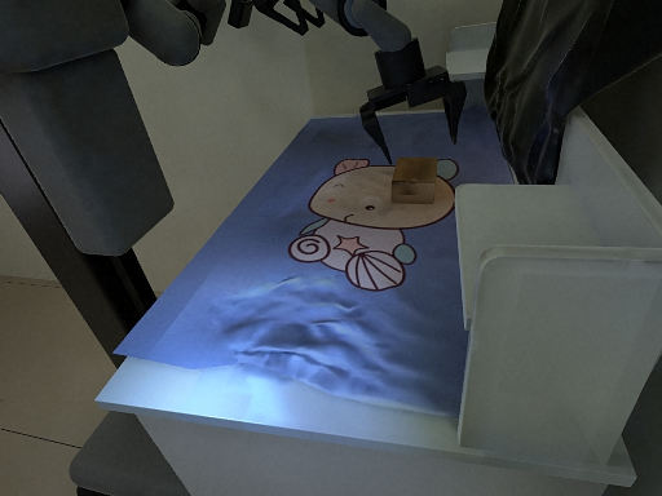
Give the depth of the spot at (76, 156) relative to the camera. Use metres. About 0.541 meters
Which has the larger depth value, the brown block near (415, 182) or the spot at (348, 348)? The brown block near (415, 182)
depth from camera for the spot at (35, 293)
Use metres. About 1.751 meters
